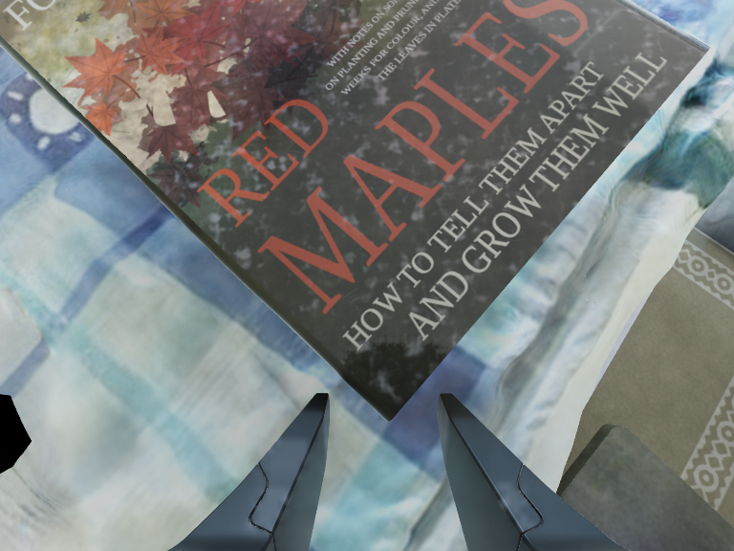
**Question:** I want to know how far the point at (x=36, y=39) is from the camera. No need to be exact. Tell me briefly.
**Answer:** About 5 inches from the camera.

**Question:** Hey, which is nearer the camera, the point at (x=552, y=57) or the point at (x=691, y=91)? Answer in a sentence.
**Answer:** That's the point at (x=552, y=57).

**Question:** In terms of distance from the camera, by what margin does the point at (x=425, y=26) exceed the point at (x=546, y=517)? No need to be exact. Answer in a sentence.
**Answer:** That's about 2 inches.

